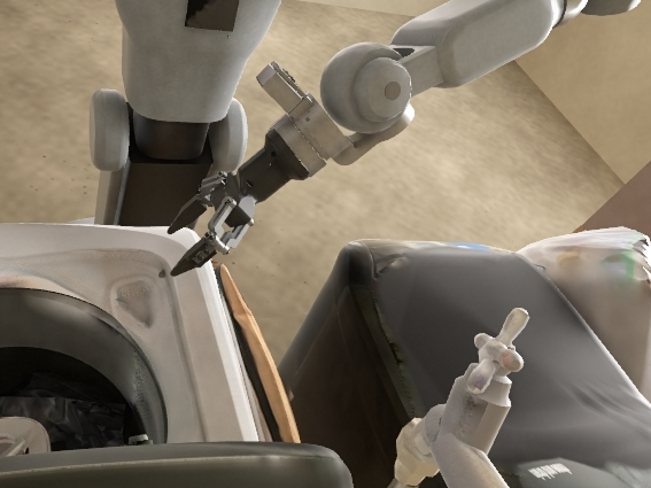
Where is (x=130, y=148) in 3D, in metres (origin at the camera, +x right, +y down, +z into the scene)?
(-0.348, -0.169, 0.946)

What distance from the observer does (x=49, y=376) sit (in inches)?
37.34

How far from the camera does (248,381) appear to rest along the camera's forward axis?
742mm

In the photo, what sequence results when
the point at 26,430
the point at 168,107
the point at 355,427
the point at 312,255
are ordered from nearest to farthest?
the point at 26,430, the point at 168,107, the point at 355,427, the point at 312,255

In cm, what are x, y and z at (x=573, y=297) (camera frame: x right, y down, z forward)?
(46.4, 10.3, 113.4)

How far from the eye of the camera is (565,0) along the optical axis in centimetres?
66.0

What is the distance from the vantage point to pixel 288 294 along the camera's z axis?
2002mm

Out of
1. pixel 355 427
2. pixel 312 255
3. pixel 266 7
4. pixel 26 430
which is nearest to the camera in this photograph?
pixel 26 430

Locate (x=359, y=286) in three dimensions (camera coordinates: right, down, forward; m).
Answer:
(0.053, 0.071, 0.948)

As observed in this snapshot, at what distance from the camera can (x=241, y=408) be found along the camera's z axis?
64.8cm

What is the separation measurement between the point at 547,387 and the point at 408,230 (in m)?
1.58

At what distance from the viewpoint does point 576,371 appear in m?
0.97

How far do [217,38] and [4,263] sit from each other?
43.5 cm

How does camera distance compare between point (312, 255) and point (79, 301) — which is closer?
point (79, 301)

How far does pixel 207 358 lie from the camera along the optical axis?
0.68 metres

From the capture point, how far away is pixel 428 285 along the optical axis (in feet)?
3.29

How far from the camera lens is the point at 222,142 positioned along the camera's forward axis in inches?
38.80

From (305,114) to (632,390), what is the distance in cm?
75.2

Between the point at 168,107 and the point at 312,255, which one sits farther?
the point at 312,255

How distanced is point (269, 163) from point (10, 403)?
630mm

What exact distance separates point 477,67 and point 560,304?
62.7cm

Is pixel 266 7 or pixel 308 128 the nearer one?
pixel 308 128

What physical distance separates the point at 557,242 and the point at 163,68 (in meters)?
0.88
